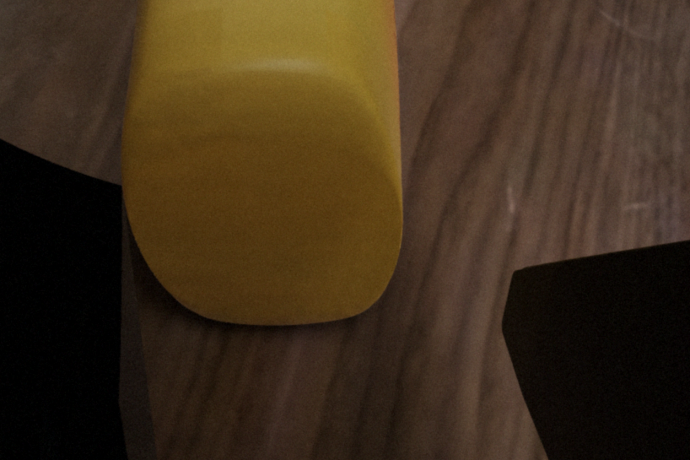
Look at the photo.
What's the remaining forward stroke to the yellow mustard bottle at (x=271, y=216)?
3.1 cm forward.

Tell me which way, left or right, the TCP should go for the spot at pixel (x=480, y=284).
Right, no doubt.

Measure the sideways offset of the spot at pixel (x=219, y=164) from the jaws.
Should be 0.7 cm to the left.

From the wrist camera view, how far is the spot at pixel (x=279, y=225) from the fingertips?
approx 3.4 cm

